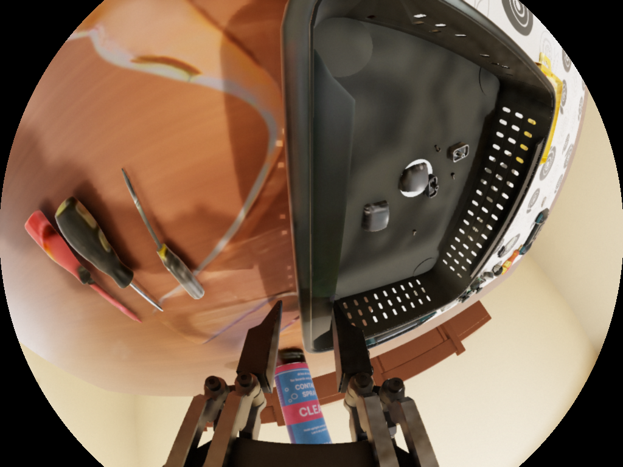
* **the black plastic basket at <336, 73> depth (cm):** 8.3
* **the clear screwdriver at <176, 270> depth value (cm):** 12.6
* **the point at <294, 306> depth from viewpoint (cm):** 21.1
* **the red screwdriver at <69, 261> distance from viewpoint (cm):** 8.7
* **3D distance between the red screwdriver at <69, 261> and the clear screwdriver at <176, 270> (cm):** 10.1
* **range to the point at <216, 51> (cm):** 6.6
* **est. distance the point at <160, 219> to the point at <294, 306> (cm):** 15.1
